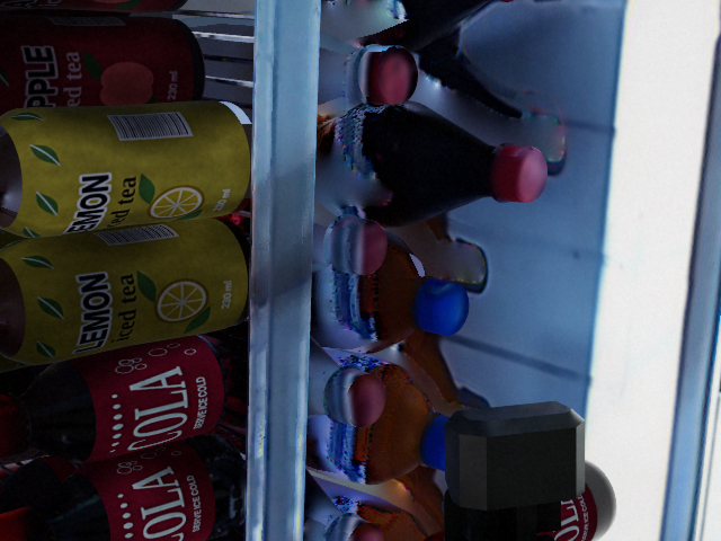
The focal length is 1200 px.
Where along the depth axis is pixel [90, 506], counting from the camera, in millimetres? Number only.
523
camera to pixel [97, 175] distance pls
Answer in millimetres. Number only.
480
For pixel [361, 335] and pixel [46, 42], which is farther from the camera?
pixel [361, 335]
What's the distance from my viewpoint to pixel [9, 415], in millimetres? Number only.
514
Can you tell how far pixel [33, 26] is from the camera, in millimetres? Number only.
509
Guess how far pixel [457, 435] is from the lens. Answer in millimetres. Number only.
530
